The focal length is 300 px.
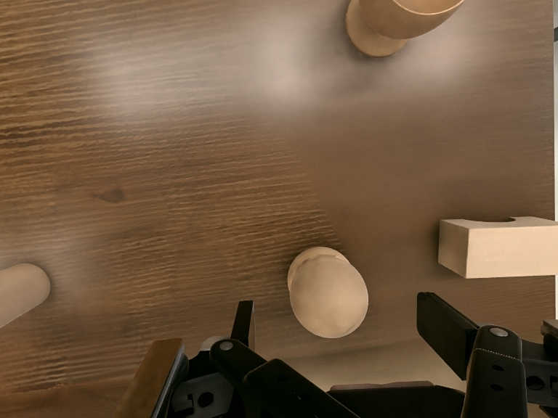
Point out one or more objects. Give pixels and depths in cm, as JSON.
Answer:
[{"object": "wooden arch block", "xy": [489, 244], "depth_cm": 17.3}]

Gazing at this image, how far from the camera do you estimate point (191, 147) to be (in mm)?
187

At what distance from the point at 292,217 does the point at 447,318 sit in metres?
0.10

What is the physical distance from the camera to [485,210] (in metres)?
0.20

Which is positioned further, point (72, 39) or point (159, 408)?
point (72, 39)

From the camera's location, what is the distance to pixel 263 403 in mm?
78

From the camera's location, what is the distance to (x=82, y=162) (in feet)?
0.61

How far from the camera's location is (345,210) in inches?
7.76

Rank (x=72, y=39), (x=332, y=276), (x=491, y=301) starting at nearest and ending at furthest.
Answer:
(x=332, y=276) → (x=72, y=39) → (x=491, y=301)

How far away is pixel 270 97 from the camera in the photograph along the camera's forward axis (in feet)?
0.61

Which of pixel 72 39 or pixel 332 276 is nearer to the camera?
pixel 332 276

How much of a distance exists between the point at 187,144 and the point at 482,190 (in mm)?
191

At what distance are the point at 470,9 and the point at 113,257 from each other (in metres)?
0.27

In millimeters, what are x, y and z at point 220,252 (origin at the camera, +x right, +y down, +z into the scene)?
(-39, 28, 198)

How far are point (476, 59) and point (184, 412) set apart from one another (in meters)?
0.23

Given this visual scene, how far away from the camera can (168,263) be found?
0.20 meters

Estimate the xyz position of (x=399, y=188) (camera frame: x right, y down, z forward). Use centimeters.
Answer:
(7.7, -1.3, 19.6)

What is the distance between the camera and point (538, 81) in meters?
0.19
